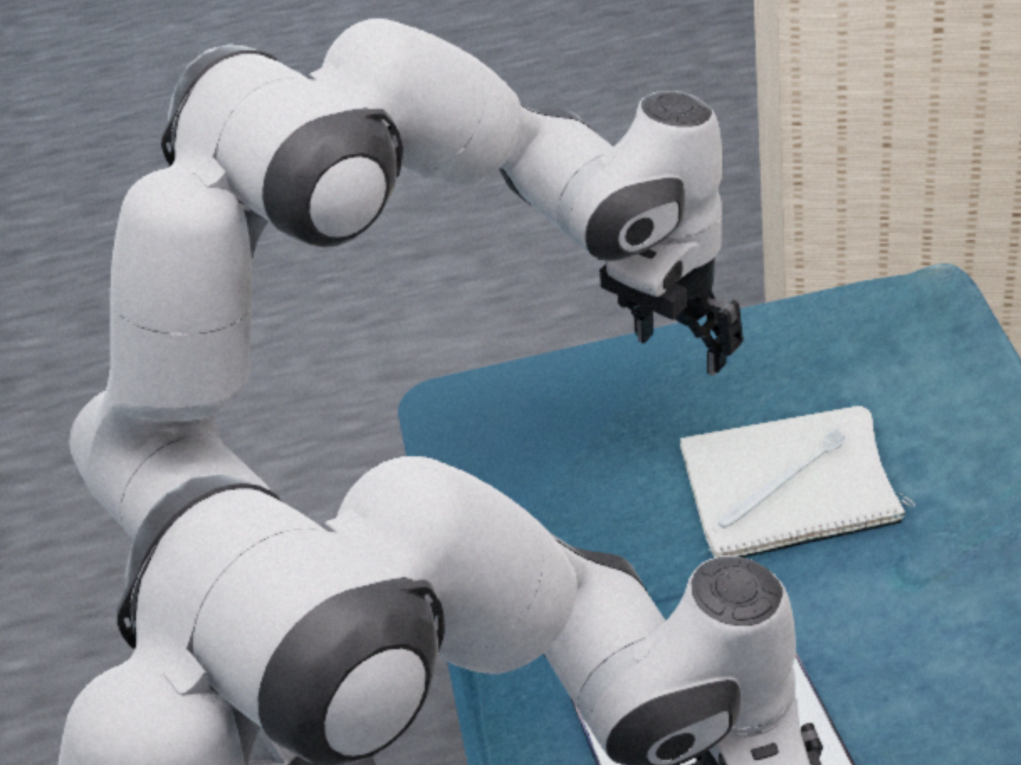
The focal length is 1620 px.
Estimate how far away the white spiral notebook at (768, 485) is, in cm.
180.1
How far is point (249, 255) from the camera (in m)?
1.28
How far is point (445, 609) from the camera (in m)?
0.98
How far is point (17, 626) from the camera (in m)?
2.70
